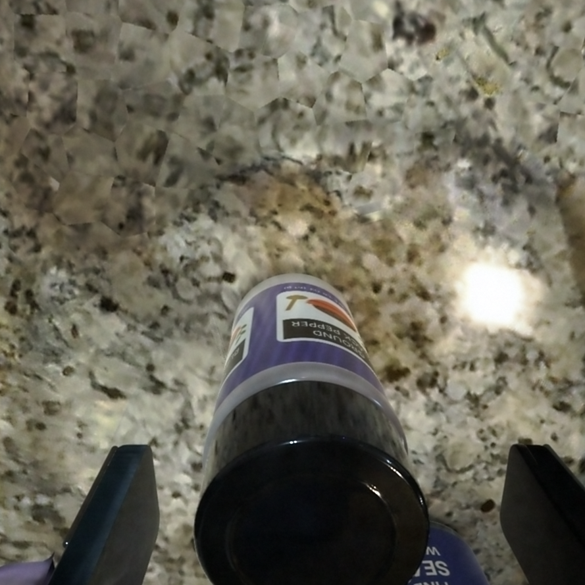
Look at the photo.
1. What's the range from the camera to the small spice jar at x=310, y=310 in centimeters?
roughly 14.5 centimeters
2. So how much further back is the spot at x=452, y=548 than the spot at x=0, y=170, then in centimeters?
roughly 3.3 centimeters
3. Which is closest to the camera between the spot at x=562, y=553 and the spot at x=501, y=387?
the spot at x=562, y=553
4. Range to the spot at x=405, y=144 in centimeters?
roughly 17.6 centimeters
